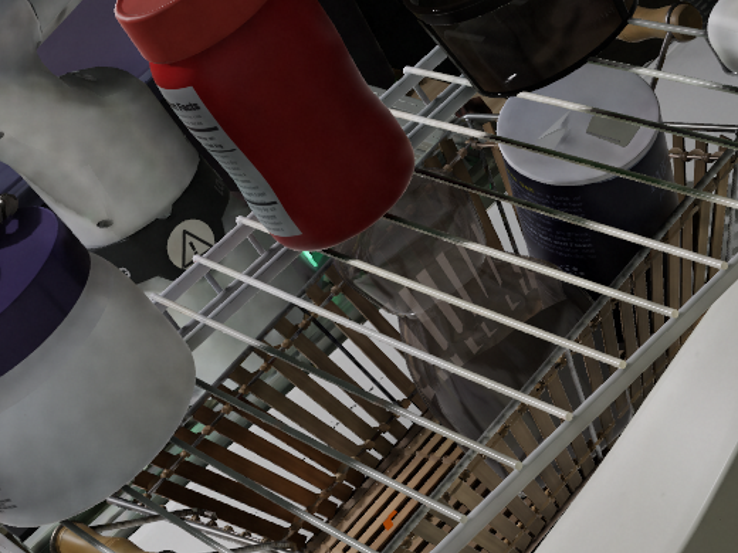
Estimate the camera's range to the white jar located at (64, 464). A rough figure will do. Spell it out.

one hundred centimetres

what's the real distance point (317, 479) to the white jar located at (64, 464)
A rough figure will do. Spell it out.

fifty-four centimetres

Point (704, 2) — depth? A rough figure will do. Spell it out.

one hundred sixty-five centimetres

